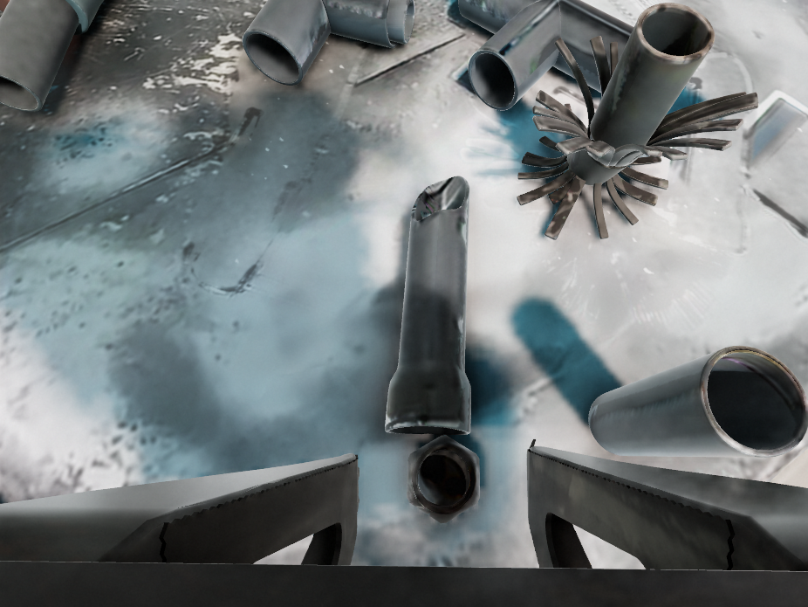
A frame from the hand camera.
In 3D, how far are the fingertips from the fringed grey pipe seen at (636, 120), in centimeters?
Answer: The separation between the fingertips and the fringed grey pipe seen at (636, 120) measures 11.8 centimeters.
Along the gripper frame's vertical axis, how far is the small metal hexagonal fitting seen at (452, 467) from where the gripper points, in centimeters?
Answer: The up/down offset of the small metal hexagonal fitting seen at (452, 467) from the tool axis, in the gripper's frame, is 1.9 centimeters down.
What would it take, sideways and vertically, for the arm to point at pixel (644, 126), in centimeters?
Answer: The alignment correction needed for pixel (644, 126) in the tool frame is 6.3 centimeters to the right and 9.3 centimeters up.
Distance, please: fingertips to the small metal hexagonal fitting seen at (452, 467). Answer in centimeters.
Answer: The Euclidean distance from the gripper fingertips to the small metal hexagonal fitting seen at (452, 467) is 4.6 centimeters.
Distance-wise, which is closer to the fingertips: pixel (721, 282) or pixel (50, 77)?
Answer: Of pixel (721, 282) and pixel (50, 77), the fingers are closer to pixel (721, 282).
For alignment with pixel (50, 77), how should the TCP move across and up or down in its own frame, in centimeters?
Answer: To center pixel (50, 77) on the tool axis, the gripper moves 17.4 centimeters to the left and 13.1 centimeters up.
